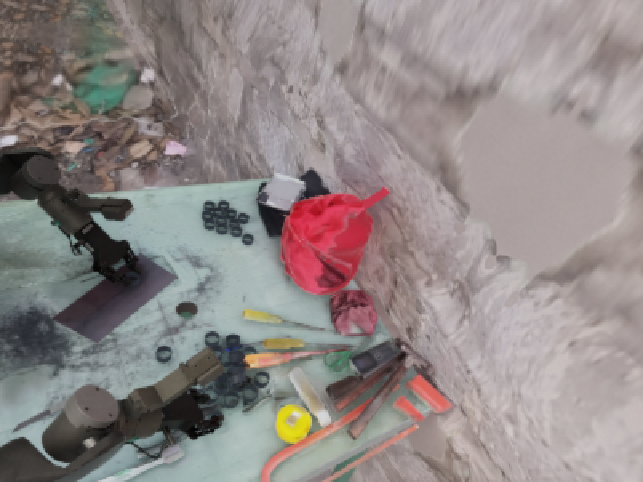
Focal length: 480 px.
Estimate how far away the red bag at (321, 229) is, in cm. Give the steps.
Physical span ≈ 18.3 cm
Opposite edges: (289, 216), (364, 247)
Span in pixels = √((364 - 289)² + (247 - 216)²) = 81 px
Distance from the camera = focal length × physical span / span in pixels = 480 × 18.3 / 81 = 108.4 cm
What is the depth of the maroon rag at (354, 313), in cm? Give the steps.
Physical span ≈ 11.8 cm
Opposite edges: (329, 313), (377, 313)
Span in pixels = 377 - 329 = 48 px
Distance from the camera = focal length × physical span / span in pixels = 480 × 11.8 / 48 = 118.0 cm
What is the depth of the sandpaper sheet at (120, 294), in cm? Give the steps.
Physical span ≈ 22.7 cm
Opposite edges: (73, 331), (160, 265)
Span in pixels = √((160 - 73)² + (331 - 265)²) = 109 px
Distance from the camera = focal length × physical span / span in pixels = 480 × 22.7 / 109 = 100.0 cm
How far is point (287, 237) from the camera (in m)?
1.148
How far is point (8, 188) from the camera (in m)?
0.923
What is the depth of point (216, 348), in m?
0.973
